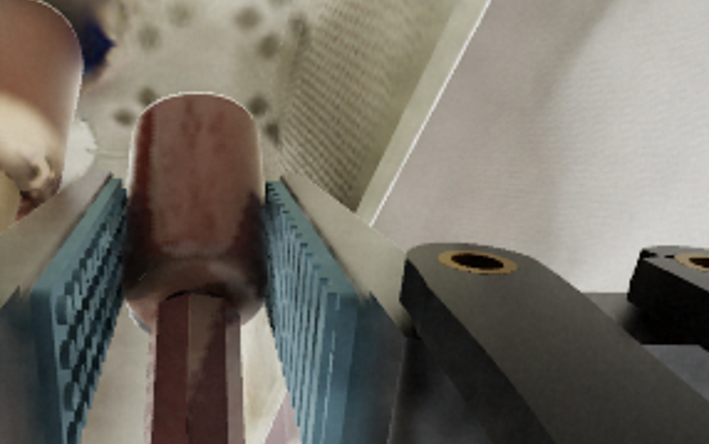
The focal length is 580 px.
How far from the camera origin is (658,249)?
0.06m

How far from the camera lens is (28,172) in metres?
0.10

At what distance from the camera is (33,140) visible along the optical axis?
97 millimetres

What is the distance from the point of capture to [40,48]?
112 mm

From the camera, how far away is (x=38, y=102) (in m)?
0.10

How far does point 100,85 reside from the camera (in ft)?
0.46

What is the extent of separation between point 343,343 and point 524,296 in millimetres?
21

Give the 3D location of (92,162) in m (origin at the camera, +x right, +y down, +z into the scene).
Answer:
(-0.075, -0.017, 0.157)

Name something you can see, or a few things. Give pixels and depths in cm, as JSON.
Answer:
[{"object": "reddish-brown polish bottle", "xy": [192, 264], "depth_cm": 9.4}]

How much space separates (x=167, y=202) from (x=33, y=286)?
4.9 centimetres

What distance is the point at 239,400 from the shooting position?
90mm

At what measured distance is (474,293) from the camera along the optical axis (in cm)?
4.4

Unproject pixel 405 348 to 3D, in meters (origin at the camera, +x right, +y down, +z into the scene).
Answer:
(0.003, 0.010, 0.047)
